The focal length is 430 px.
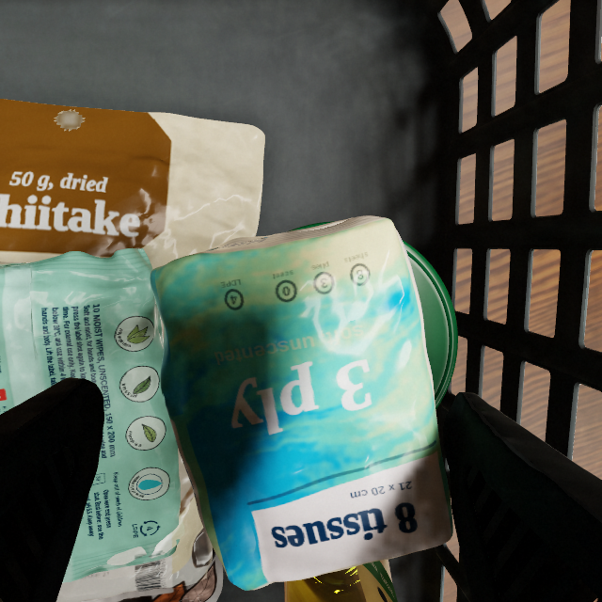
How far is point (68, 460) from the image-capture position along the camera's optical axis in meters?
0.082

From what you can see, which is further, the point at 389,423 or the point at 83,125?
the point at 83,125

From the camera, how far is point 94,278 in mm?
142

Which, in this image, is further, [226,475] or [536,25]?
[536,25]

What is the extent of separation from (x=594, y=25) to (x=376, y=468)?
11.9 centimetres

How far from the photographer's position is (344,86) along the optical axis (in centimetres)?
18.8

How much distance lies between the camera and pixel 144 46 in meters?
0.182

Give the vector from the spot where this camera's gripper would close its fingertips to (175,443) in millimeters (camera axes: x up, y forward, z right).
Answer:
(-31, 70, -43)

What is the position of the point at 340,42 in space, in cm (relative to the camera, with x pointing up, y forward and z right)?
(11.1, 18.6, 1.7)

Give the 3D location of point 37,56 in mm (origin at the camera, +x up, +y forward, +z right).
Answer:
(101, 180, -109)

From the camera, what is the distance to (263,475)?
93mm

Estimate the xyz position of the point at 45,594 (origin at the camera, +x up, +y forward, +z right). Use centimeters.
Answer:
(-5.1, 7.5, -4.4)

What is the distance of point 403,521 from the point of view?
0.305 feet

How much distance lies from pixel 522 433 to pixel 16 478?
0.084 meters

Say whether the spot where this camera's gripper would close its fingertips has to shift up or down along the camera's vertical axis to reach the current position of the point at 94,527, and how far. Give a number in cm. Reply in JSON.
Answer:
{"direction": "down", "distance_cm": 6.1}

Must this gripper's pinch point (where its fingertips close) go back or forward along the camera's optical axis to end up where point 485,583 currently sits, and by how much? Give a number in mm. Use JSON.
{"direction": "back", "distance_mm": 19}

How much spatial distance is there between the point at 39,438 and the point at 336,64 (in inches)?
7.08

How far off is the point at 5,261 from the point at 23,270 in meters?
0.019

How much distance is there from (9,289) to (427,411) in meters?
0.128

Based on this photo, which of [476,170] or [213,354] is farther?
[476,170]

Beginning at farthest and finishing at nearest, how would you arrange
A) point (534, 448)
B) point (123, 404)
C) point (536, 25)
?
point (123, 404) → point (536, 25) → point (534, 448)

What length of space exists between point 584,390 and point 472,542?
0.204 m

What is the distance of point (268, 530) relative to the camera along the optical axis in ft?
0.311

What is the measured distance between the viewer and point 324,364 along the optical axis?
8.6cm

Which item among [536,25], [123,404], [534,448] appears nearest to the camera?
[534,448]

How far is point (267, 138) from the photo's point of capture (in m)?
0.189

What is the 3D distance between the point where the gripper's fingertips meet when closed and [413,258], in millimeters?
53
